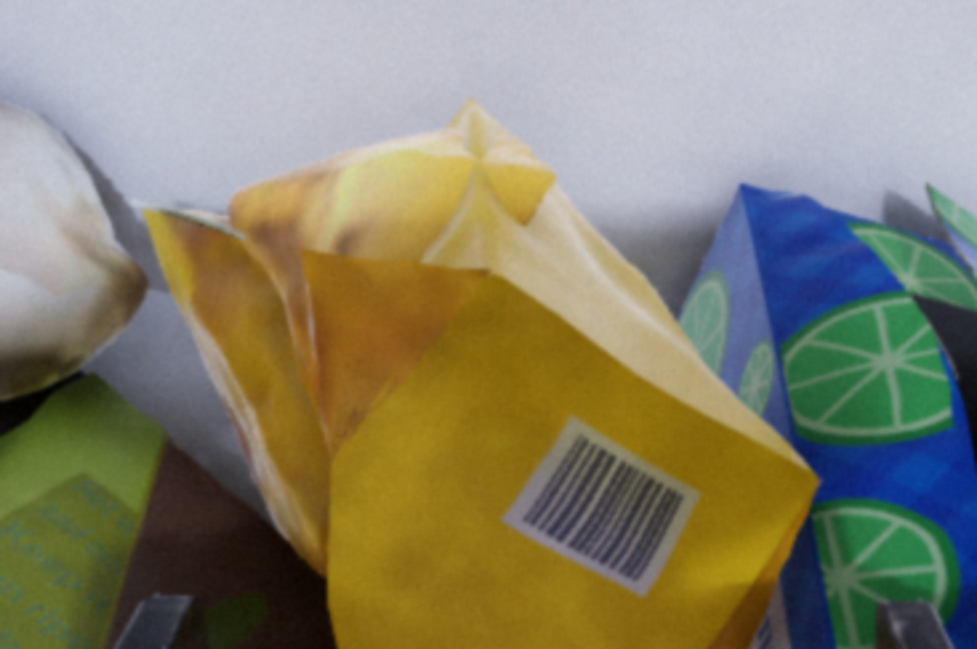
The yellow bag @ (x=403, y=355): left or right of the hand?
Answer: left
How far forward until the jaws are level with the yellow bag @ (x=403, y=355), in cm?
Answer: about 2.5 cm
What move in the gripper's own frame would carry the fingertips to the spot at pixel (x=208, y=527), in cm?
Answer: left by 6.9 cm, down by 2.8 cm, forward by 7.5 cm
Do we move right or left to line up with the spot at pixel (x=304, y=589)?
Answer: left
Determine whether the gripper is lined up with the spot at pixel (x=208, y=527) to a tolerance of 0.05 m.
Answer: nope
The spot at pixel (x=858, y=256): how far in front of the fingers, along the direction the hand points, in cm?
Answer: about 11.1 cm
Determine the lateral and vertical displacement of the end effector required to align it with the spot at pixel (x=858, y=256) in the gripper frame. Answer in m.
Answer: right by 0.063 m, up by 0.017 m
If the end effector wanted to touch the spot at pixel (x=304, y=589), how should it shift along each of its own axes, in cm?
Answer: left by 4.9 cm, down by 3.7 cm, forward by 6.7 cm
